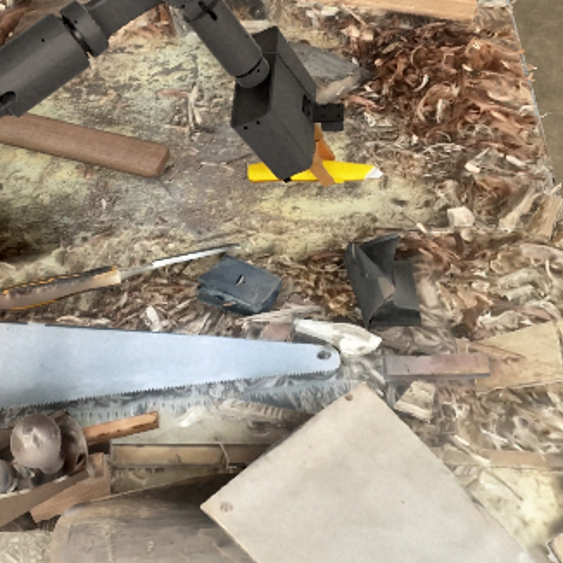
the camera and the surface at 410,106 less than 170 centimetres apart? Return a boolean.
True
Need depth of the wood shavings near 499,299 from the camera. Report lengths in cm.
About 108.0 centimetres
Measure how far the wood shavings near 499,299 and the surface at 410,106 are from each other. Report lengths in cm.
About 31.1 centimetres
